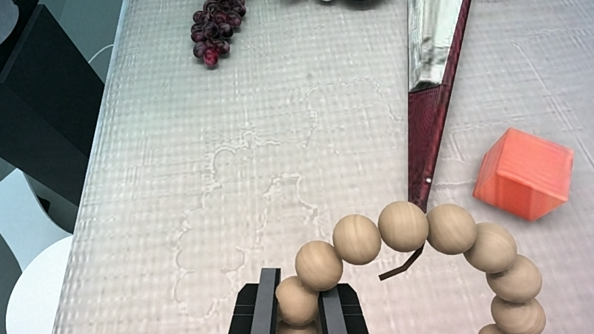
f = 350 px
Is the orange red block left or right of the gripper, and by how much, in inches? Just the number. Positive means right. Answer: 7.6
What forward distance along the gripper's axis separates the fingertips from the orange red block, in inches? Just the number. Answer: 6.2
